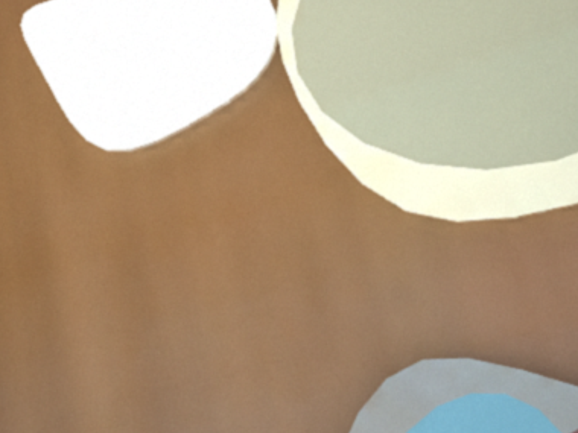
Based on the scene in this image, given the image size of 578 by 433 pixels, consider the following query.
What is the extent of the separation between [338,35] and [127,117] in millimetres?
31

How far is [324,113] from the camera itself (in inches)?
5.92

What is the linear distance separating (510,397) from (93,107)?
6.8 centimetres

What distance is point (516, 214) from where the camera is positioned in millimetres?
140

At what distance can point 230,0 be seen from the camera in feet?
0.521

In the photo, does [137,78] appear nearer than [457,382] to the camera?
No

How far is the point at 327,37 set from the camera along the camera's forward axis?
0.153 meters

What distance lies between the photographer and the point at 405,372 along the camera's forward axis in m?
0.139

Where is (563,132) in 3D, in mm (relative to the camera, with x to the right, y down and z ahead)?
(32, -10, 141)

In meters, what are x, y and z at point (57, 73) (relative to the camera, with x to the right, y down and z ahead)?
(-0.033, -0.020, 0.164)

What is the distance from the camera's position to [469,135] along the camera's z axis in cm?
14.4

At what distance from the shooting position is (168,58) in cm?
15.9

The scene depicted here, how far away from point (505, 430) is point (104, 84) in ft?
0.233

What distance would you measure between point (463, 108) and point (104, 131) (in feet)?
0.161

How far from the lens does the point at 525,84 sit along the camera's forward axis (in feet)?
0.471

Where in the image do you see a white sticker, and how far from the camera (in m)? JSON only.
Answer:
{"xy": [136, 81], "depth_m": 0.160}

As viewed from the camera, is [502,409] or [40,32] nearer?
[502,409]
